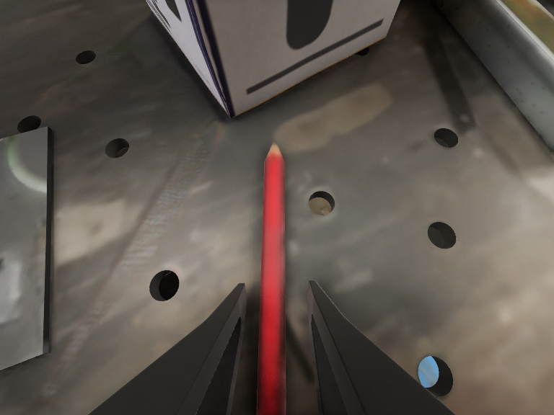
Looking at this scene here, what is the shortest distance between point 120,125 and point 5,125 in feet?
0.27

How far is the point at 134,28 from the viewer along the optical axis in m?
0.20

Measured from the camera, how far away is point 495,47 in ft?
0.54

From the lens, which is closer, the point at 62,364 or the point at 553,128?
the point at 62,364

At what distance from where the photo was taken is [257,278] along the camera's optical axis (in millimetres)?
122

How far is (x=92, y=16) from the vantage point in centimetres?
20.1

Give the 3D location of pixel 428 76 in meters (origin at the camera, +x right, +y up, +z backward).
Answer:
(0.117, 0.101, -0.173)

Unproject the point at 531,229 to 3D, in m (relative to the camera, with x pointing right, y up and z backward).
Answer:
(0.148, -0.013, -0.130)

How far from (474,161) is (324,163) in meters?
0.10

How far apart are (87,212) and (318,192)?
0.464ft

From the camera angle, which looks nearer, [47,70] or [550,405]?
[550,405]

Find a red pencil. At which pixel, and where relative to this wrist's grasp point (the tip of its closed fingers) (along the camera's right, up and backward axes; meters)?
(270, 394), offset (-0.003, -0.040, 0.013)

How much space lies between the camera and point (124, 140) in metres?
0.16

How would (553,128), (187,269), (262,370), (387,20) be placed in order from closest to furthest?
(262,370)
(187,269)
(553,128)
(387,20)

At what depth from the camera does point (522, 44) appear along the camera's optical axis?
5.89 inches

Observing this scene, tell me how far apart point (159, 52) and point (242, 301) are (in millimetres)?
206

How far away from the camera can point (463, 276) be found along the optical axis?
12.1 cm

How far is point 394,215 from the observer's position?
13.4cm
